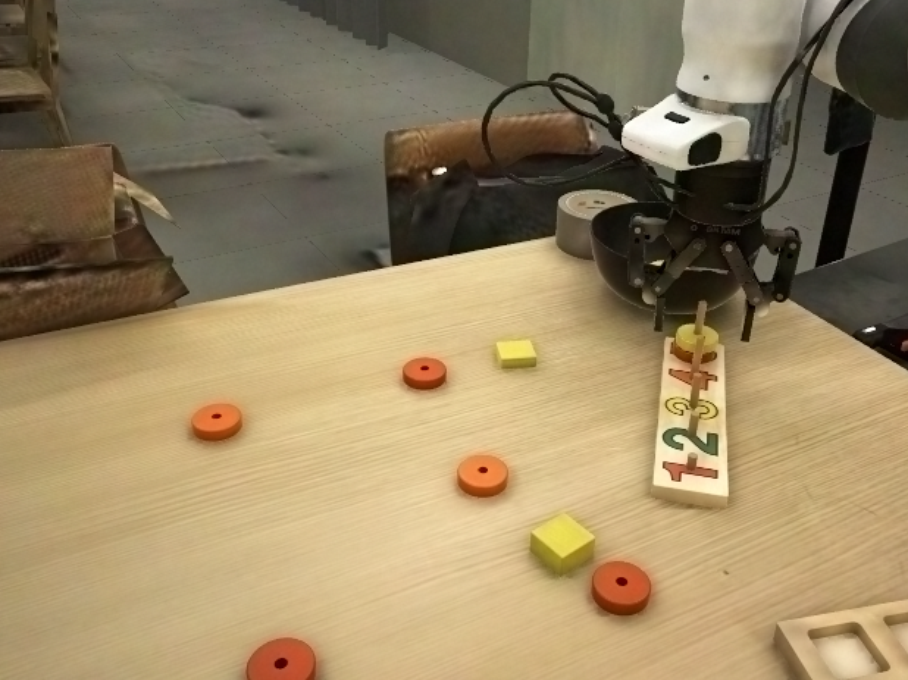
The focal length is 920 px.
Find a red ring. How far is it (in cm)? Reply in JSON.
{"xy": [609, 579], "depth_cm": 57.5}
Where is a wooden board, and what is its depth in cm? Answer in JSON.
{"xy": [703, 423], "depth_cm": 72.8}
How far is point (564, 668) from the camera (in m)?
0.526
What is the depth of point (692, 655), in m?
0.539
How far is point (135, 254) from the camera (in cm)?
97.0
